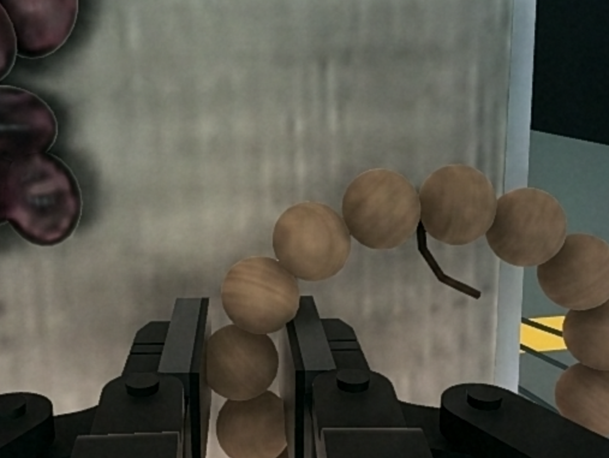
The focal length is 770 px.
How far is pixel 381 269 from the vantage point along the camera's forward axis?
20.2cm

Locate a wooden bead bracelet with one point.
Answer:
(508,224)

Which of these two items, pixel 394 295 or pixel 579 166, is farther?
pixel 579 166

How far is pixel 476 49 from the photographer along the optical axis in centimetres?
19.4

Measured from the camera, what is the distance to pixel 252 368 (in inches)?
5.52

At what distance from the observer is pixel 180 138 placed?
0.181 meters

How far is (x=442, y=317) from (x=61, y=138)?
0.358 feet

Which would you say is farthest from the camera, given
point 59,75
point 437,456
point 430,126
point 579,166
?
point 579,166

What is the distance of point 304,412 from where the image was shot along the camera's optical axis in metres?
0.124

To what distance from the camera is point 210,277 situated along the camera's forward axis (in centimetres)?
19.1

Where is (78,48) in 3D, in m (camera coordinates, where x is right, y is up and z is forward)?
(-0.051, 0.041, 0.171)

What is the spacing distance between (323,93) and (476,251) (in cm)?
6.0

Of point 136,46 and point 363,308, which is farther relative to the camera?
point 363,308

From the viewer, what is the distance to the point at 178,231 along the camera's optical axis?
0.611 ft

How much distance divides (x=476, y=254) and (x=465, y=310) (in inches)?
0.62

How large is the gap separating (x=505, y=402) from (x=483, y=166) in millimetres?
101

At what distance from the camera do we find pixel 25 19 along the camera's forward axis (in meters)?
0.151

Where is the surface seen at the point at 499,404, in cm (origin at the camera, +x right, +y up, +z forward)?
(2.7, -2.4, 11.0)
